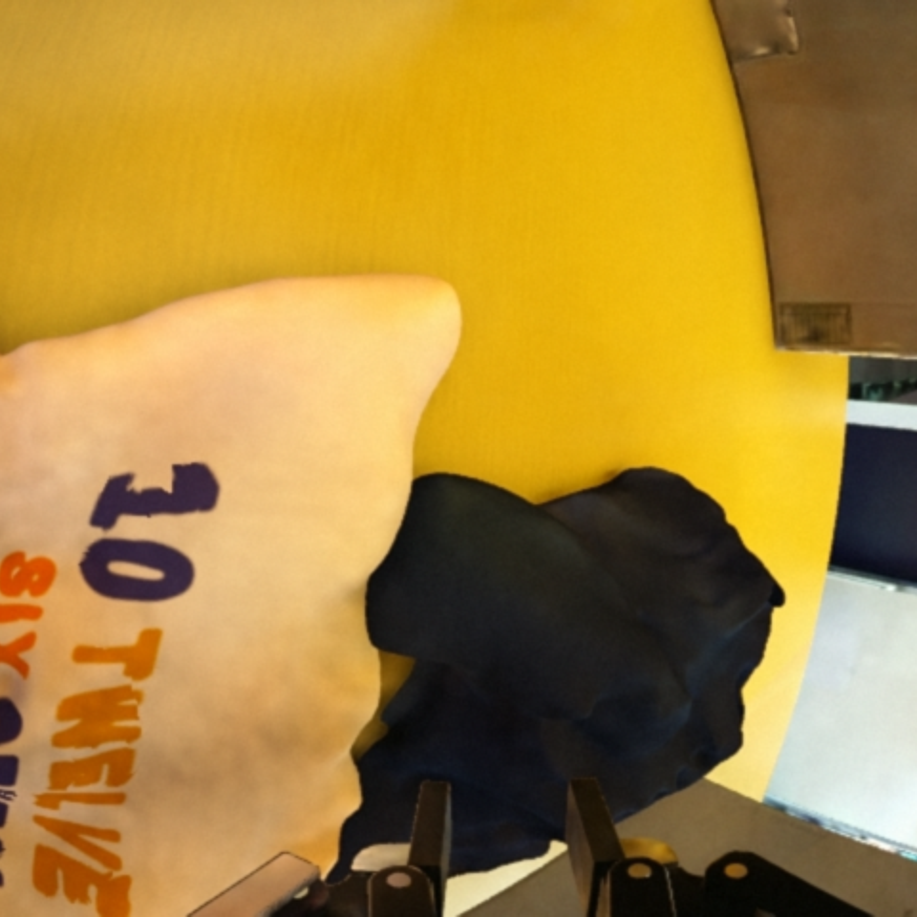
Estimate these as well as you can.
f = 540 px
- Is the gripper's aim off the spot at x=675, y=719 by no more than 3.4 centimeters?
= No
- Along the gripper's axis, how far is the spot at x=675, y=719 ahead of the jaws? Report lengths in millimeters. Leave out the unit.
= 65
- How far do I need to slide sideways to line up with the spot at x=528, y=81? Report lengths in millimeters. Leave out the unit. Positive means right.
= +19
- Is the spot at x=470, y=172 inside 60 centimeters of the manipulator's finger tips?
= Yes
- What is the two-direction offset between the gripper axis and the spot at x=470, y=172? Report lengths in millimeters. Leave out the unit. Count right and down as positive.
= -12, -235
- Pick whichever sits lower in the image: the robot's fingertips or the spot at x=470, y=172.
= The robot's fingertips
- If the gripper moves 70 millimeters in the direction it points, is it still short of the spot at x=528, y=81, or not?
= Yes
